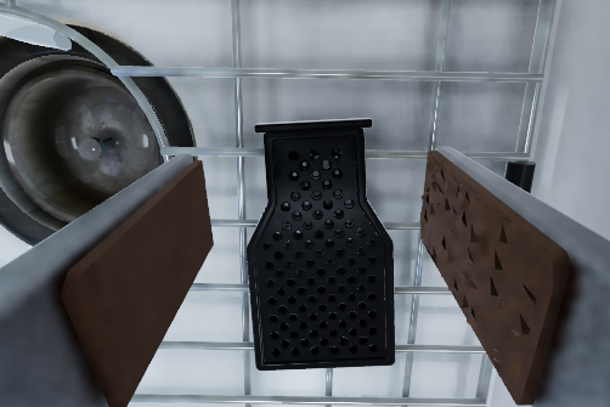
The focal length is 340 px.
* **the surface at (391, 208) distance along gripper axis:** 2 inches
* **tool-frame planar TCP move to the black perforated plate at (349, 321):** 1 inch right, 2 inches down
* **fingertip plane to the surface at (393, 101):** 2 inches
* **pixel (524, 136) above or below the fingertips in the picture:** Above
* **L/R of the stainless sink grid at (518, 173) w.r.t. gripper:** Right
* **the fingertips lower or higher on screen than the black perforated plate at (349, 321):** Higher
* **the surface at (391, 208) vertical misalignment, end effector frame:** 1 inch down
